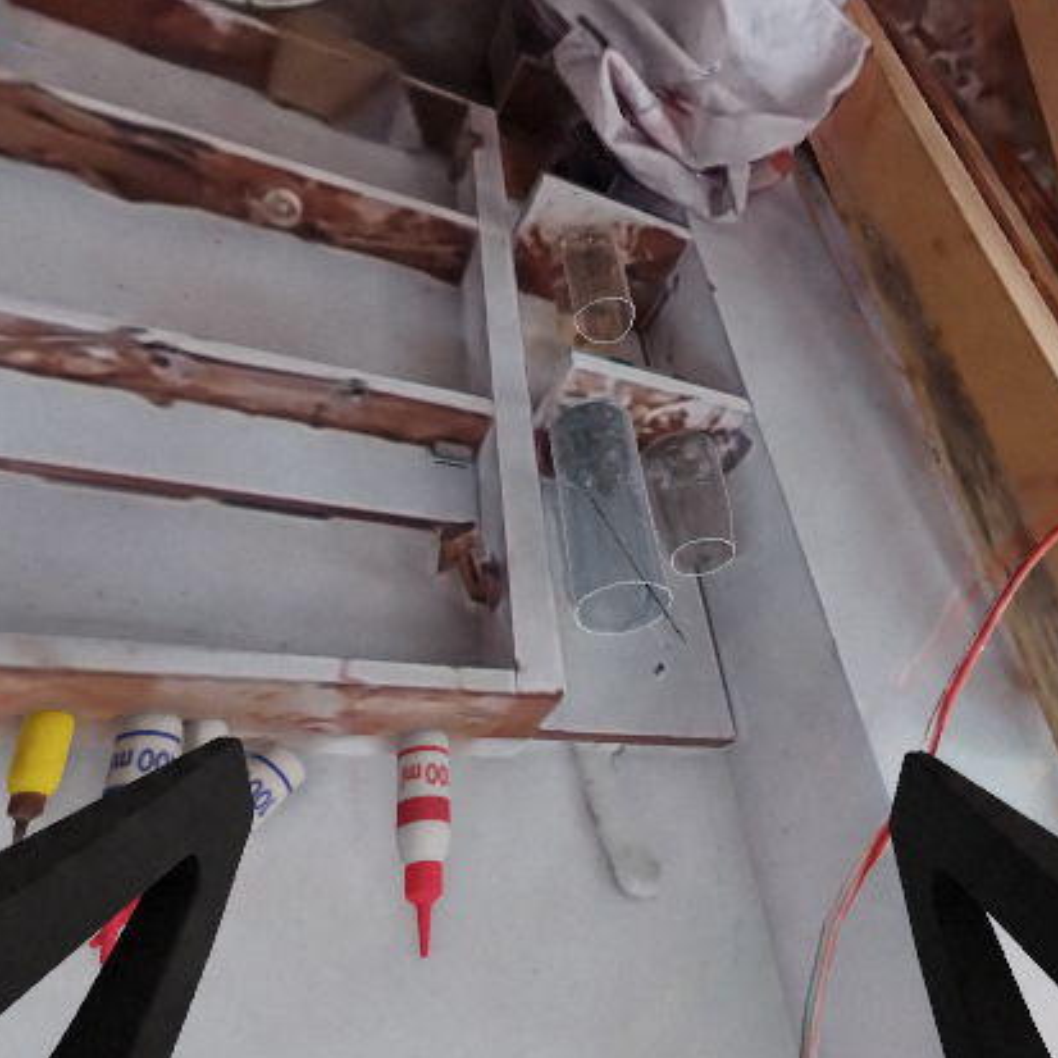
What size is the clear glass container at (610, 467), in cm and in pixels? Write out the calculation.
True size ~ 21.9 cm
Opposite edges: (573, 399), (631, 632)
Size in pixels = sqrt((631 - 573)**2 + (632 - 399)**2) = 240 px
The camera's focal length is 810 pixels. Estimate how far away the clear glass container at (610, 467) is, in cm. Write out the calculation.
Distance = focal length * true size / size in pixels = 810 * 21.9 / 240 = 73.9 cm
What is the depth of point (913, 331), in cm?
88.7
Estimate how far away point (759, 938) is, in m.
0.689
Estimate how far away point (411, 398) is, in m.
0.732
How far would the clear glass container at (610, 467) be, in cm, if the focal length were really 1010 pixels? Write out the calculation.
Distance = focal length * true size / size in pixels = 1010 * 21.9 / 240 = 92.2 cm
